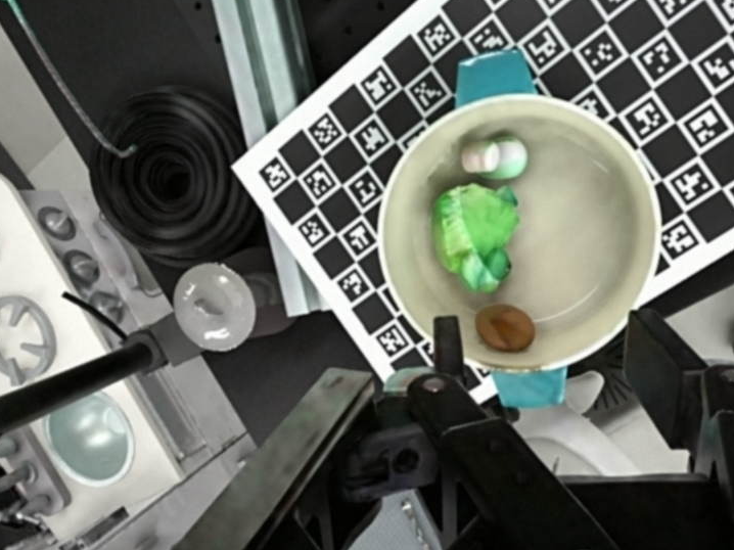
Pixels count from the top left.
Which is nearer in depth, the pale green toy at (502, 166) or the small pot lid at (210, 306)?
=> the pale green toy
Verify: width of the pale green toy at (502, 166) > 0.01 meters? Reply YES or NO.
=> YES
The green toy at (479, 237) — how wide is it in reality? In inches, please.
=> 1.6 inches
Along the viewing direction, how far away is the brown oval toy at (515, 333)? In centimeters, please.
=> 29.1 centimeters
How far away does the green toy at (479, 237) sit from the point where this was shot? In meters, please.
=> 0.290 meters
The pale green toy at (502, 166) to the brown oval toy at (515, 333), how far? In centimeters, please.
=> 8.6 centimeters
